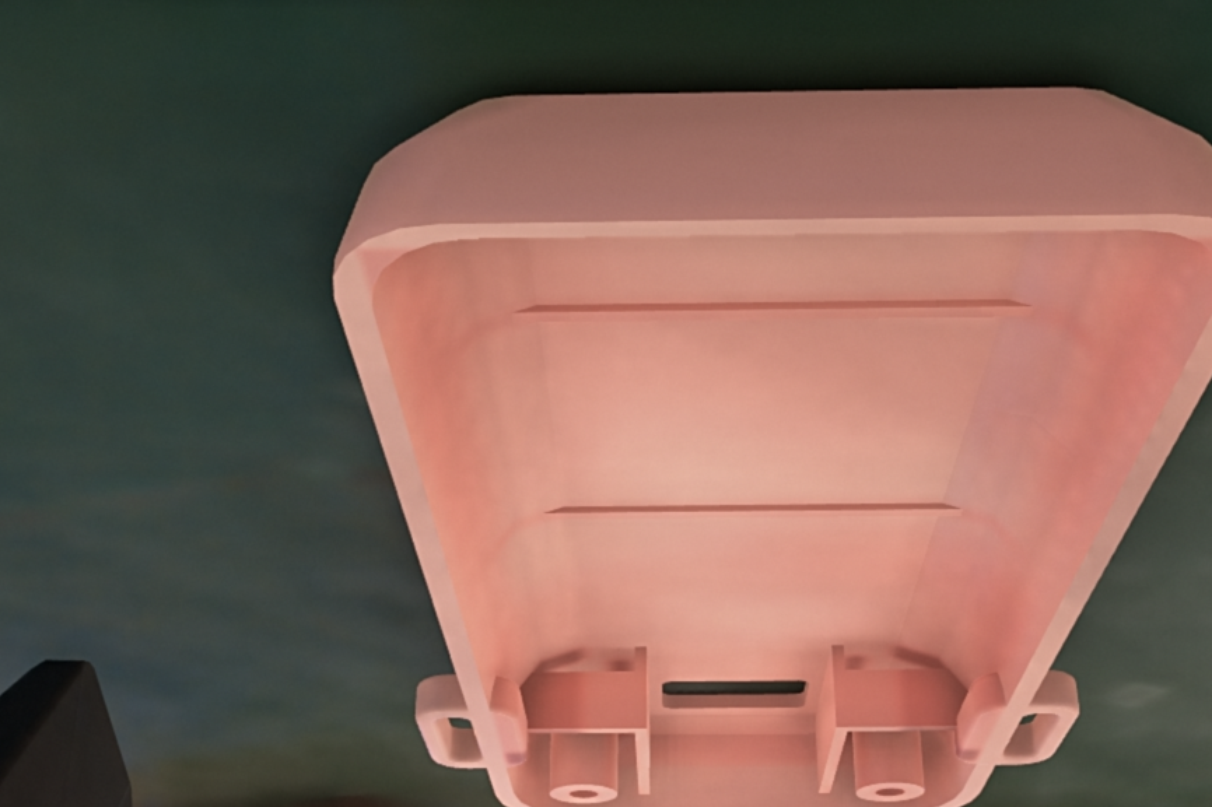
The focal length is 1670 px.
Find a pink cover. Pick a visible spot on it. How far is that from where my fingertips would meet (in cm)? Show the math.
Where the fingertips would meet: at (685, 703), depth ≈ 10.5 cm
Pink cover: at (608, 399), depth ≈ 10.3 cm
Forward = object depth - fingertip depth = 10.3 - 10.5 = -0.2 cm
Right of the fingertips ≈ -0.5 cm
Down from the fingertips ≈ -1.9 cm
Total distance = sqrt(forward^2 + right^2 + down^2) = sqrt((-0.2)^2 + (-0.5)^2 + (-1.9)^2) = 2.0 cm
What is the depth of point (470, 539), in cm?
10.9
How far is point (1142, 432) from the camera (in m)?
0.09
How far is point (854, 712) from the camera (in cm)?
13.6
